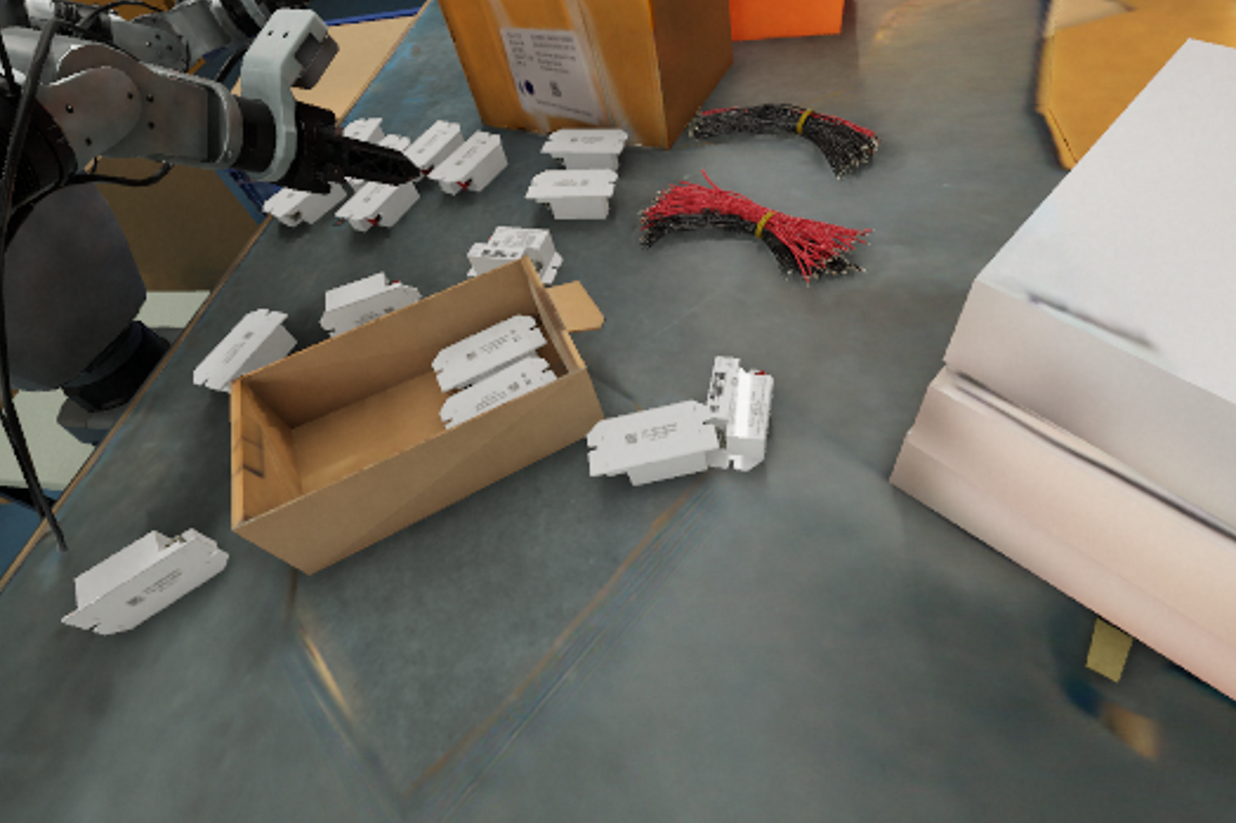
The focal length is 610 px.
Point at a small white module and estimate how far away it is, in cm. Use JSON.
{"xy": [104, 595], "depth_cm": 37.2}
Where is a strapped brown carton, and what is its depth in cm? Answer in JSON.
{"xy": [626, 45], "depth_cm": 55.0}
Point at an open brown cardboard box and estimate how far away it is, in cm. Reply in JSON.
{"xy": [314, 482], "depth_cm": 44.3}
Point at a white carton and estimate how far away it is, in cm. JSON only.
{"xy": [1232, 567], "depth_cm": 23.1}
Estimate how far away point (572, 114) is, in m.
0.635
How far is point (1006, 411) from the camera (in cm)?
27.5
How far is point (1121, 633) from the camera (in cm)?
31.1
